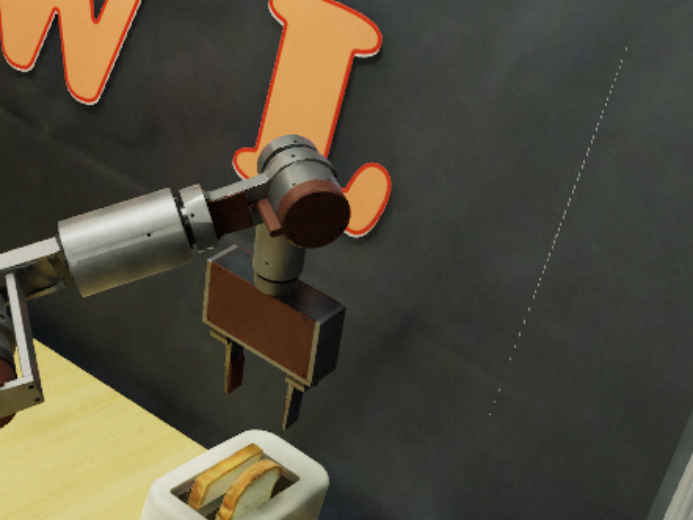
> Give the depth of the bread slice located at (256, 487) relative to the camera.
1.27 m.
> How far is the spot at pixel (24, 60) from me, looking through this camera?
1.73 m.
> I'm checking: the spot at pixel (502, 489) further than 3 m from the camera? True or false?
False.
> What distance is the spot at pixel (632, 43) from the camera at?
1.27 m.
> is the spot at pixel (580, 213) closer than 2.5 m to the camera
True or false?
True.
